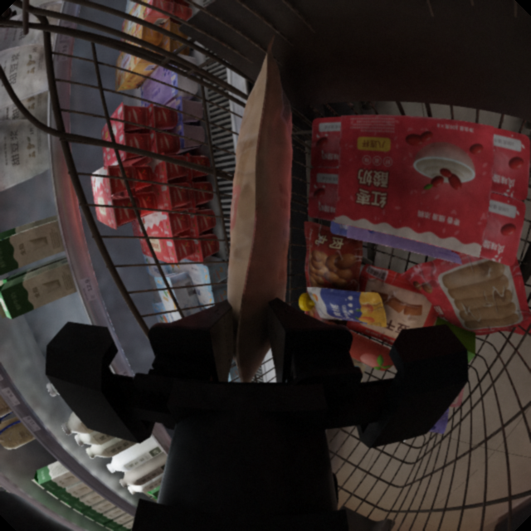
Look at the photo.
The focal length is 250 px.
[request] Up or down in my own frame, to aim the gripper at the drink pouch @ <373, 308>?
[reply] down
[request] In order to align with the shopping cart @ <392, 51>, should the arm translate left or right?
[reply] right
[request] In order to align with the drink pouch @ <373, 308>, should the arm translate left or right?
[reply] right
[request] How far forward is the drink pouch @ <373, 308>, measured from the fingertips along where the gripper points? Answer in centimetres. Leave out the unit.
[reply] 13
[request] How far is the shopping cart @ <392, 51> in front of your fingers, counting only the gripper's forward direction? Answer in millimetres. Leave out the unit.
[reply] 14
